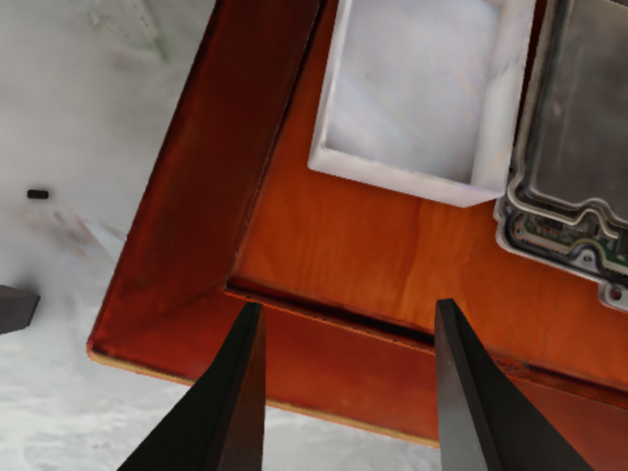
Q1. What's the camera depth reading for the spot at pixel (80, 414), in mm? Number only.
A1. 704

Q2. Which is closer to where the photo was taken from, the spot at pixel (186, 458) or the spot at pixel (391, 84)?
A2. spot at pixel (186, 458)

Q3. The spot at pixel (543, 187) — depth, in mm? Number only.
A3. 322

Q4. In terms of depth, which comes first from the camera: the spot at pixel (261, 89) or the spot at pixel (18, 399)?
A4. spot at pixel (261, 89)

